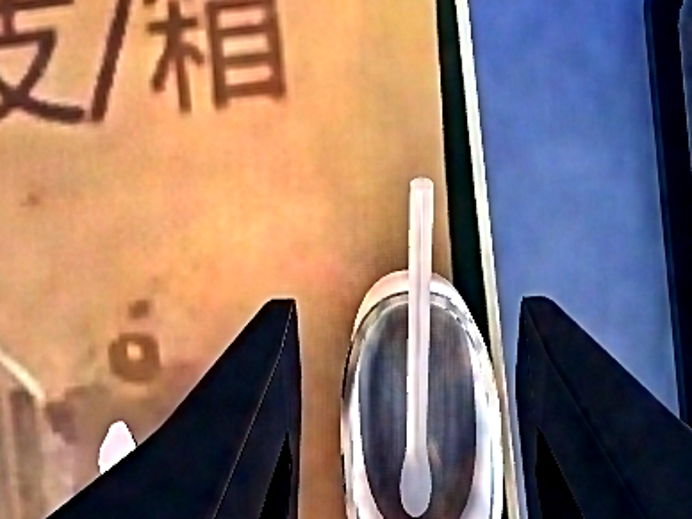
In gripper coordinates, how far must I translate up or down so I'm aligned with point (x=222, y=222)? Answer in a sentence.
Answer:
It's 1.1 inches down.
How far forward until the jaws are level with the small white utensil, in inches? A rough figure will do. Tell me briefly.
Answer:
Close to 1 inch.
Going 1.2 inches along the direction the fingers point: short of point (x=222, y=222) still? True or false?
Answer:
true
